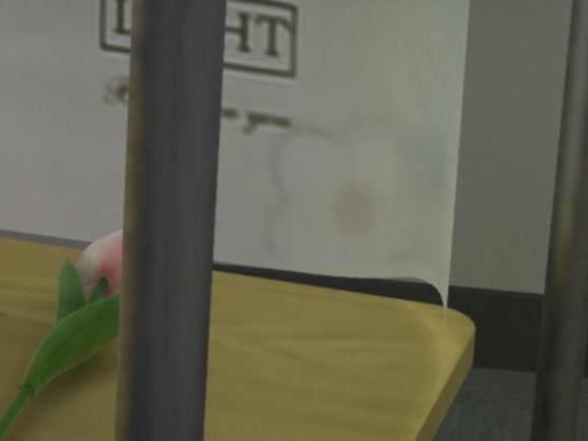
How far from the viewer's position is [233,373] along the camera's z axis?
1.368m

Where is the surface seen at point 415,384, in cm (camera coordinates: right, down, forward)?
(5.3, 7.2, 136.8)

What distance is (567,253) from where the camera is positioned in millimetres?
1450

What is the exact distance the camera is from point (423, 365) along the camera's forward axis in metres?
1.386

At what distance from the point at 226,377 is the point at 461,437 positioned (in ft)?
5.495

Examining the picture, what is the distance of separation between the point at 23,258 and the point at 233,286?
10.1cm

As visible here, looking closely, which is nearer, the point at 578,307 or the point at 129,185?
the point at 129,185

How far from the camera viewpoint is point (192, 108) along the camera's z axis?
2.372ft

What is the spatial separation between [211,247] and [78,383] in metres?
0.612

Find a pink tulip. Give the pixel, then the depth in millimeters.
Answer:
[93,287], 1407 millimeters

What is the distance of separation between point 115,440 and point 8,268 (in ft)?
2.310

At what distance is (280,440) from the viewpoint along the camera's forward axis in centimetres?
130.8

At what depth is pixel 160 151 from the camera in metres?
0.726

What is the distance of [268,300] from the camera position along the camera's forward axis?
144.3 centimetres

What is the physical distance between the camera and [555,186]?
4.746 ft

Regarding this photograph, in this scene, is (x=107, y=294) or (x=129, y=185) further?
(x=107, y=294)

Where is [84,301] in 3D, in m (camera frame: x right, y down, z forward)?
(-0.092, 0.036, 1.373)
